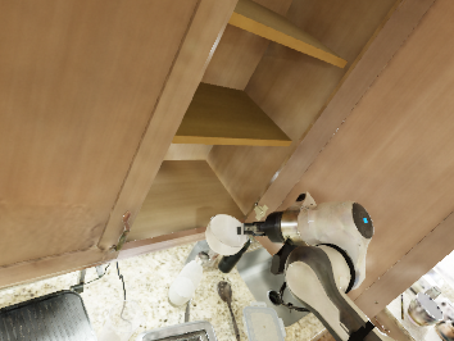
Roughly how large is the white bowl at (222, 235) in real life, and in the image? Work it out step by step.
Physical size ≈ 10.8 cm
Edge pixels: (207, 226), (244, 244)
Size in the image = √((244 - 207)² + (244 - 226)²) = 41 px
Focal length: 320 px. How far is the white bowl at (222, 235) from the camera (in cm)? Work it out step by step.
Distance from the camera = focal length × physical size / size in the image = 320 × 10.8 / 41 = 84.3 cm
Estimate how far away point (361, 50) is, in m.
0.794
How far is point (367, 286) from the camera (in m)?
0.841
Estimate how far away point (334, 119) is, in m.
0.827
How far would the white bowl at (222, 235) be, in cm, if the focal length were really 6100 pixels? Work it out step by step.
Distance from the camera = focal length × physical size / size in the image = 6100 × 10.8 / 41 = 1606.8 cm
